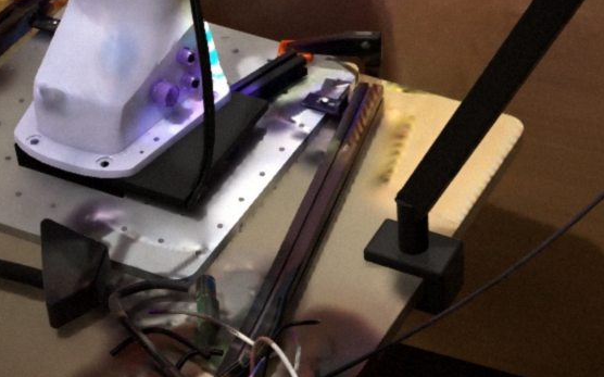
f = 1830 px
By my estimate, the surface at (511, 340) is two hundred twenty-two centimetres from the camera.
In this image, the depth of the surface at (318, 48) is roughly one hundred eighty-six centimetres.
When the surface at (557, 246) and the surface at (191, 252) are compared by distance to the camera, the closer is the surface at (191, 252).
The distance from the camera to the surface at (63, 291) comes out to one hundred fifty-nine centimetres.
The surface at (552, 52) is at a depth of one hundred ninety centimetres.
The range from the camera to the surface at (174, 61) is one hundred seventy-four centimetres.
